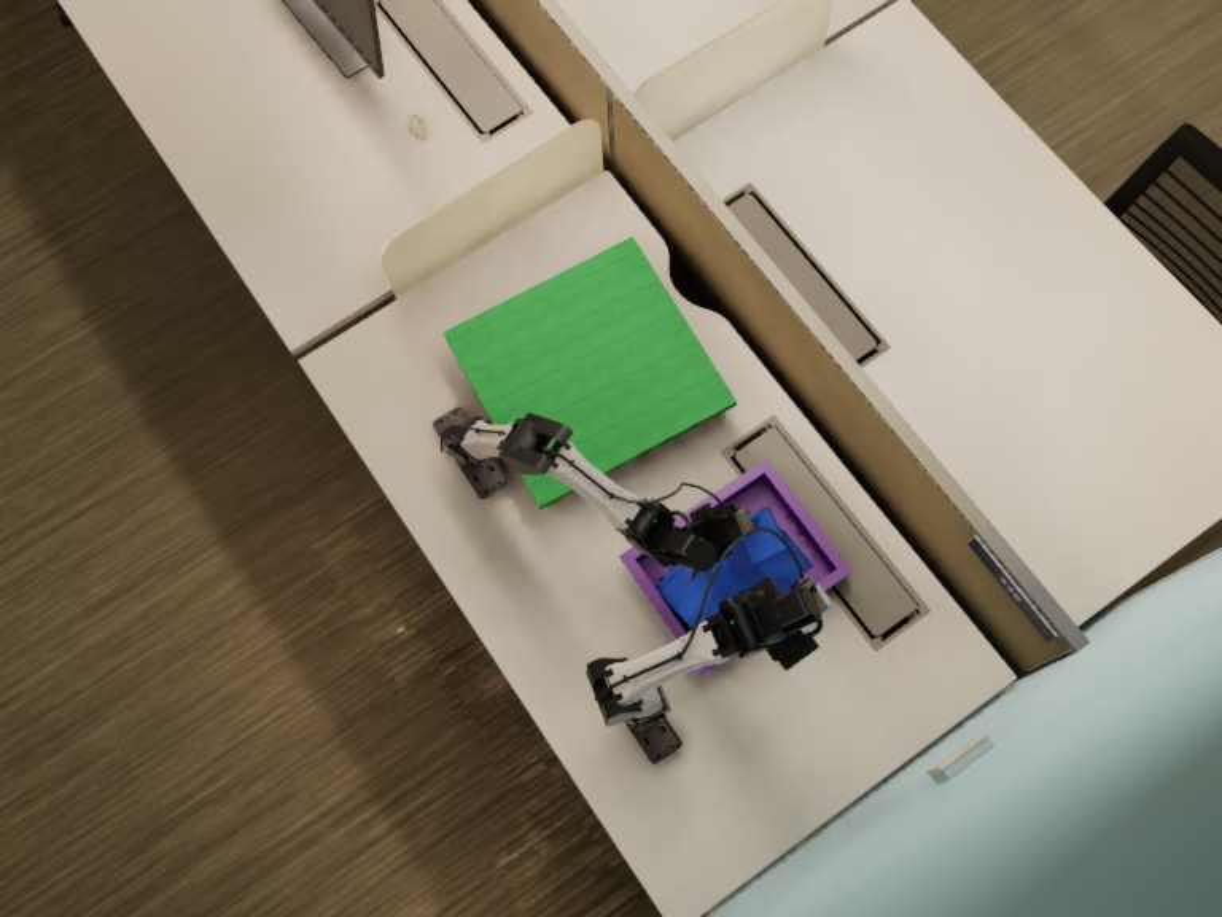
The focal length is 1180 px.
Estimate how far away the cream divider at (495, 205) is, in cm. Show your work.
True size ~ 54.4 cm
Opposite edges: (385, 273), (601, 140)
Size in pixels = sqrt((601 - 385)**2 + (273 - 140)**2) = 254 px
Distance from the camera = focal length * true size / size in pixels = 1180 * 54.4 / 254 = 252.7 cm
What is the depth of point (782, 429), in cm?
243.1
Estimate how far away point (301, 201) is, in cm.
264.1
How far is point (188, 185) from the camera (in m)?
2.663
